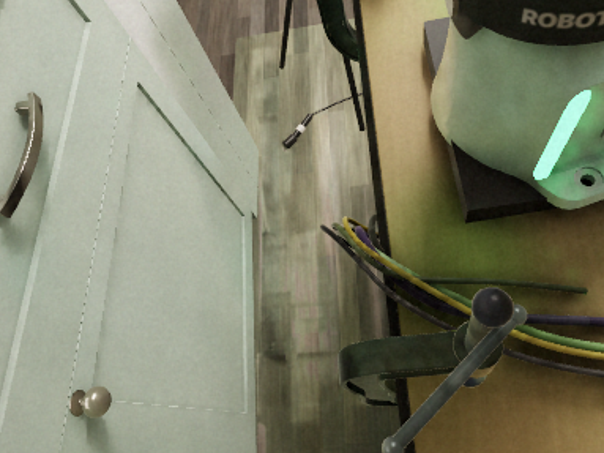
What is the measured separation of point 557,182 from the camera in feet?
0.962

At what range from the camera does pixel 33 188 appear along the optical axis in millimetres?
493

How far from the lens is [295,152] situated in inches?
51.49

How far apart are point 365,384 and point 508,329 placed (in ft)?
0.496

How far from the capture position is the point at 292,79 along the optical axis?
1.415 meters

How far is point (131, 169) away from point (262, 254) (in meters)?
0.567

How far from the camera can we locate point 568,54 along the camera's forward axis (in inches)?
8.94

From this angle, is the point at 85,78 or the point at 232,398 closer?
the point at 85,78

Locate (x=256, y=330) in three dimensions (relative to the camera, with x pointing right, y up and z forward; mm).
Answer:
(-104, -241, 1129)

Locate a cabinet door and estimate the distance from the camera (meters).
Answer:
(150, 289), 0.683 meters

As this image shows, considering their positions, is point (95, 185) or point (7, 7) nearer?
point (7, 7)

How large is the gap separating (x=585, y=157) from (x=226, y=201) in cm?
80.5

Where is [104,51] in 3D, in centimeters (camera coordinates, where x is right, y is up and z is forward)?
(-25.2, 22.5, 63.3)

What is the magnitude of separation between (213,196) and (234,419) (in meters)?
0.419

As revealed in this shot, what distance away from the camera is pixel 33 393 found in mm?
454

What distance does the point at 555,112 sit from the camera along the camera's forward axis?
24.8 cm

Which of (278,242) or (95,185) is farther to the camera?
(278,242)

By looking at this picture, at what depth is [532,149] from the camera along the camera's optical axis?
11.01 inches
